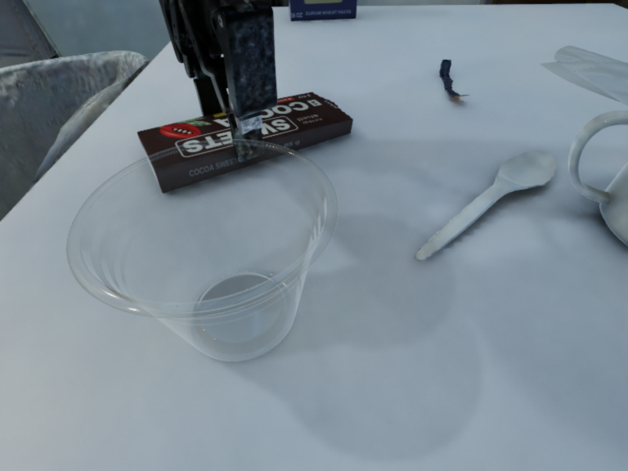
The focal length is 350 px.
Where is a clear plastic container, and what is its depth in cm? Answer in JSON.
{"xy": [163, 256], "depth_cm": 16.6}
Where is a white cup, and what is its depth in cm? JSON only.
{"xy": [619, 200], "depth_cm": 21.3}
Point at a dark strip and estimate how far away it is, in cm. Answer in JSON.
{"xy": [444, 78], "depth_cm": 39.8}
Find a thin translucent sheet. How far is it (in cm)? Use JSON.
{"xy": [584, 70], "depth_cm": 40.9}
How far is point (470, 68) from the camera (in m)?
0.423
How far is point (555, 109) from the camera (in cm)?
34.3
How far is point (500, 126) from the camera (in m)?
0.321
